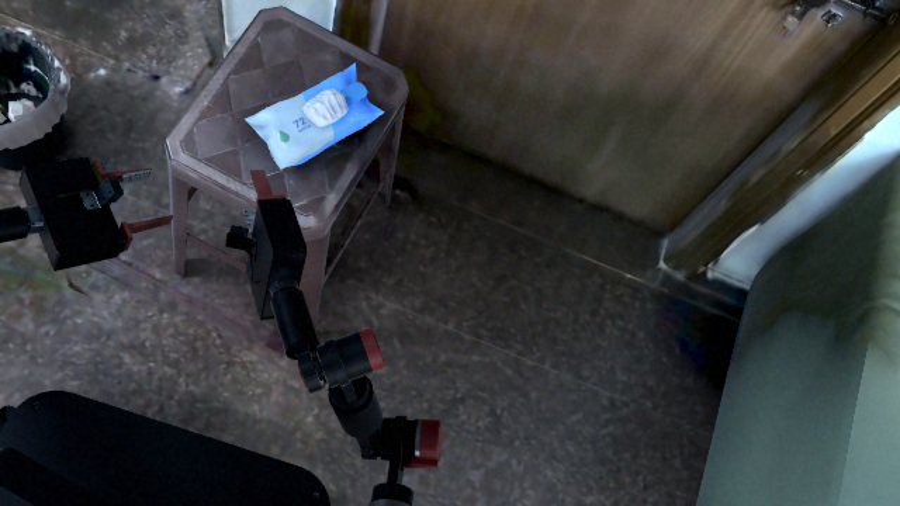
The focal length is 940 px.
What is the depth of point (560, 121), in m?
2.004
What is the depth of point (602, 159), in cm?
207.2
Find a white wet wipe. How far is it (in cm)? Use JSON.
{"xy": [333, 104], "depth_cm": 154.5}
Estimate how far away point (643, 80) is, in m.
1.794
